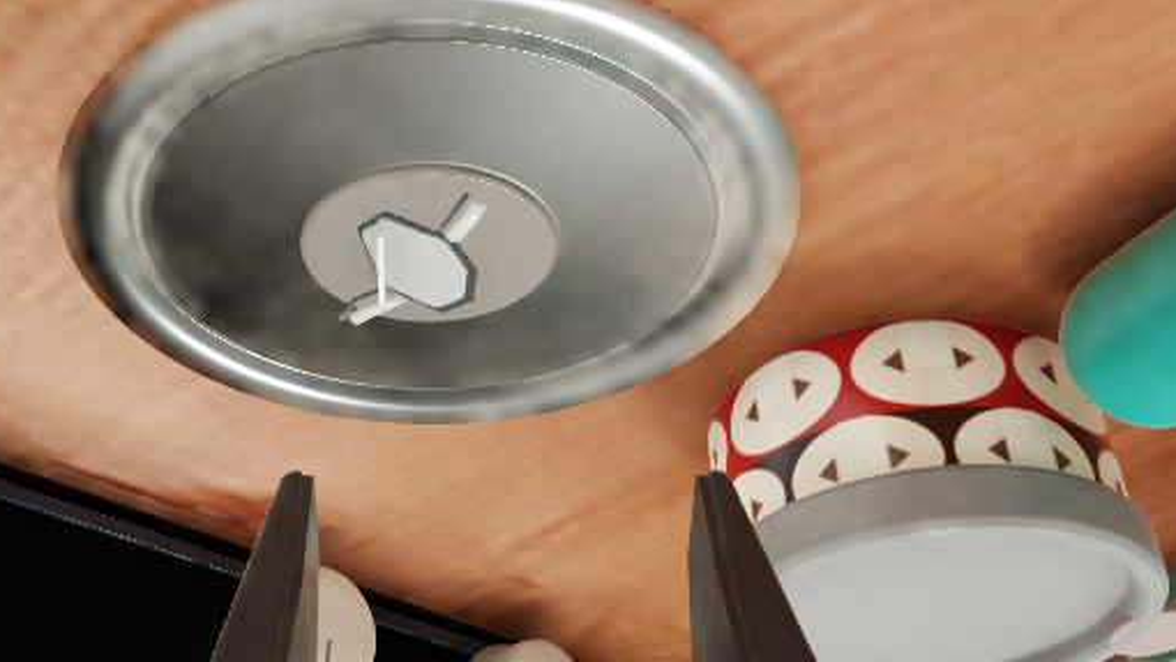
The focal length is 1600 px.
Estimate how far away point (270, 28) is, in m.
0.190
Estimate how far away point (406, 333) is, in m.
0.241
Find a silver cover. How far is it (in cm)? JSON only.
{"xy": [294, 192], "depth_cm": 21.4}
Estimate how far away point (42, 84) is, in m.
0.202
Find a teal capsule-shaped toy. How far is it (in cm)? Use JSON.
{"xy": [1142, 310], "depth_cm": 21.2}
